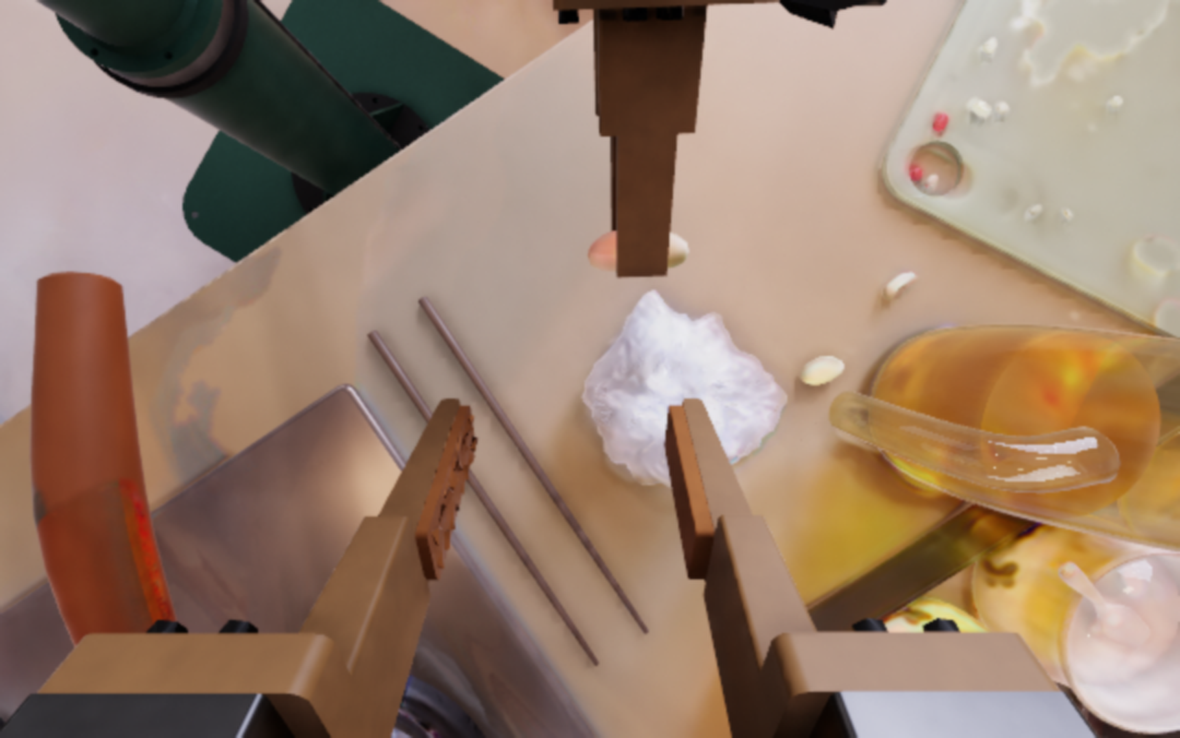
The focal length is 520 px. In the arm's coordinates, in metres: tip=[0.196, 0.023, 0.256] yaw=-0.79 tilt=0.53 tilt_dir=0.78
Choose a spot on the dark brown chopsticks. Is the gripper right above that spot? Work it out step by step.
Dark brown chopsticks: pixel (469, 371)
Where the gripper would land: (584, 374)
Error right in the picture ~ -0.066 m
Error up in the picture ~ 0.003 m
Picture right, in the arm's axes = (cos(yaw), sin(yaw)) = (cos(-0.79), sin(-0.79)) = (0.704, -0.710)
Picture up, in the arm's axes = (-sin(yaw), cos(yaw)) = (0.710, 0.704)
Move = error right * picture right + error up * picture up = -0.066 * (0.704, -0.710) + 0.003 * (0.710, 0.704) = (-0.044, 0.049) m
Target = tip + move = (0.196, 0.023) + (-0.044, 0.049) = (0.152, 0.072) m
Length of the move = sqrt((-0.044)**2 + 0.049**2) = 0.066 m
Lined up (within 0.02 m)? 0.066 >= 0.02, so no
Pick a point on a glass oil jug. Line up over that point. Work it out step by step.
Glass oil jug: pixel (1077, 403)
Where the gripper would land: (584, 374)
Error right in the picture ~ 0.177 m
Error up in the picture ~ -0.003 m
Picture right, in the arm's axes = (cos(yaw), sin(yaw)) = (cos(-0.79), sin(-0.79)) = (0.704, -0.710)
Picture up, in the arm's axes = (-sin(yaw), cos(yaw)) = (0.710, 0.704)
Move = error right * picture right + error up * picture up = 0.177 * (0.704, -0.710) + (-0.003) * (0.710, 0.704) = (0.122, -0.128) m
Target = tip + move = (0.196, 0.023) + (0.122, -0.128) = (0.318, -0.105) m
Length of the move = sqrt(0.122**2 + (-0.128)**2) = 0.177 m
Lined up already (within 0.02 m)? 0.177 >= 0.02, so no
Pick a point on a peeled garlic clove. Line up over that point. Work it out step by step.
Peeled garlic clove: pixel (821, 371)
Where the gripper would land: (584, 374)
Error right in the picture ~ 0.136 m
Error up in the picture ~ 0.002 m
Picture right, in the arm's axes = (cos(yaw), sin(yaw)) = (cos(-0.79), sin(-0.79)) = (0.704, -0.710)
Picture up, in the arm's axes = (-sin(yaw), cos(yaw)) = (0.710, 0.704)
Move = error right * picture right + error up * picture up = 0.136 * (0.704, -0.710) + 0.002 * (0.710, 0.704) = (0.097, -0.095) m
Target = tip + move = (0.196, 0.023) + (0.097, -0.095) = (0.293, -0.072) m
Length of the move = sqrt(0.097**2 + (-0.095)**2) = 0.136 m
Lined up already (within 0.02 m)? 0.136 >= 0.02, so no
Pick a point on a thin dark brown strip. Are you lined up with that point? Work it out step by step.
Thin dark brown strip: pixel (498, 519)
Where the gripper would land: (584, 374)
Error right in the picture ~ -0.051 m
Error up in the picture ~ -0.085 m
Picture right, in the arm's axes = (cos(yaw), sin(yaw)) = (cos(-0.79), sin(-0.79)) = (0.704, -0.710)
Picture up, in the arm's axes = (-sin(yaw), cos(yaw)) = (0.710, 0.704)
Move = error right * picture right + error up * picture up = -0.051 * (0.704, -0.710) + (-0.085) * (0.710, 0.704) = (-0.096, -0.024) m
Target = tip + move = (0.196, 0.023) + (-0.096, -0.024) = (0.100, -0.001) m
Length of the move = sqrt((-0.096)**2 + (-0.024)**2) = 0.099 m
Lined up (within 0.02 m)? 0.099 >= 0.02, so no
